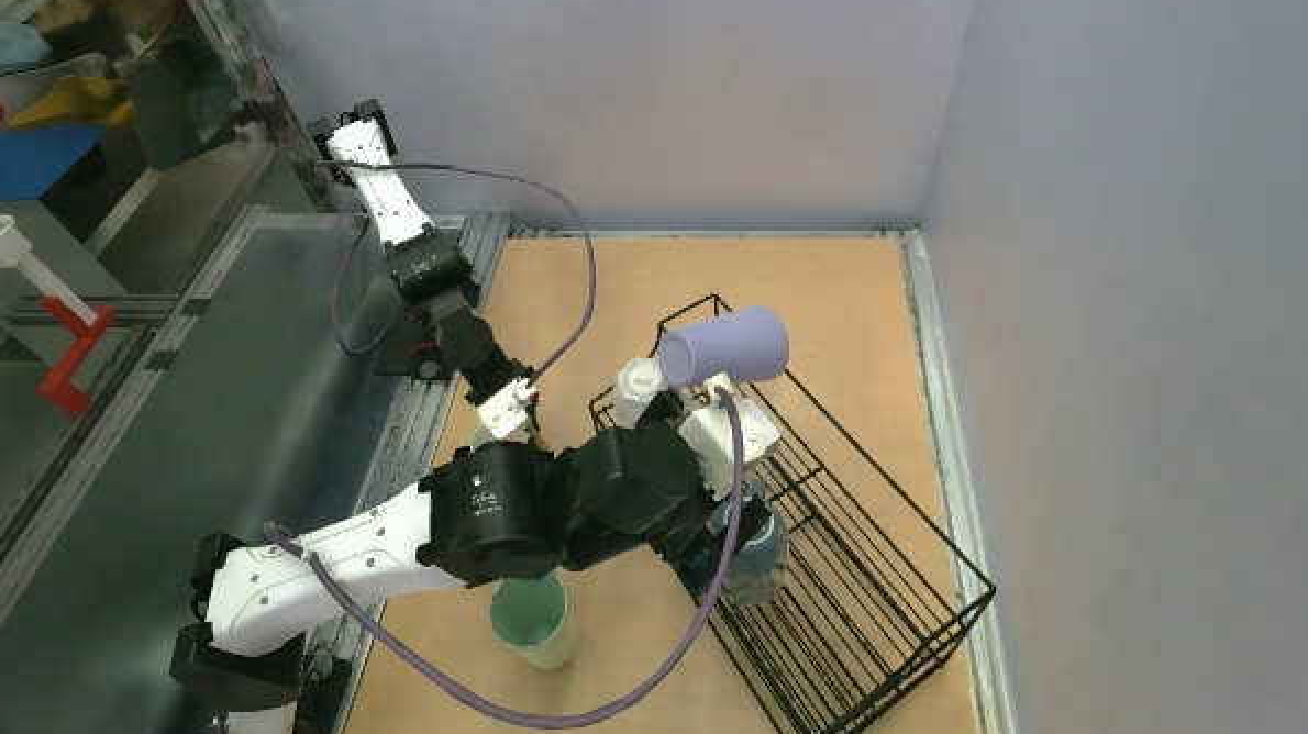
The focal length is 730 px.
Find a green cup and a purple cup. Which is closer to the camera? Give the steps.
Green cup: pixel (544, 623), depth ≈ 90.0 cm
Purple cup: pixel (726, 343), depth ≈ 77.0 cm
Comparison: 77.0 < 90.0
Closer to the camera: purple cup
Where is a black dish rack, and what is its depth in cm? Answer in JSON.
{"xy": [856, 730], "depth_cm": 74.6}
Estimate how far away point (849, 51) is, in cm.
109.6
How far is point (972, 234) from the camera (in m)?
0.990
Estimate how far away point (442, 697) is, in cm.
86.1
